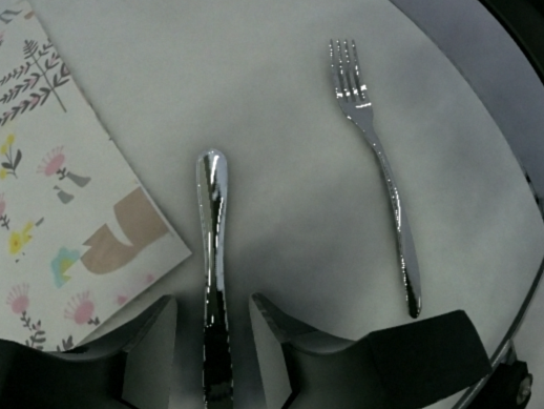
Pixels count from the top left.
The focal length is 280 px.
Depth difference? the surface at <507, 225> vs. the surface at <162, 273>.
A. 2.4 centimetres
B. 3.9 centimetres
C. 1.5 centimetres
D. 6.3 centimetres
D.
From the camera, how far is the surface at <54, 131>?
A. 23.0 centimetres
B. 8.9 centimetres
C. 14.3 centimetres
C.
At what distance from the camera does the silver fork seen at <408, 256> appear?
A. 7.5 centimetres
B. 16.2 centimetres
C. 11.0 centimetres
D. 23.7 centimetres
B.
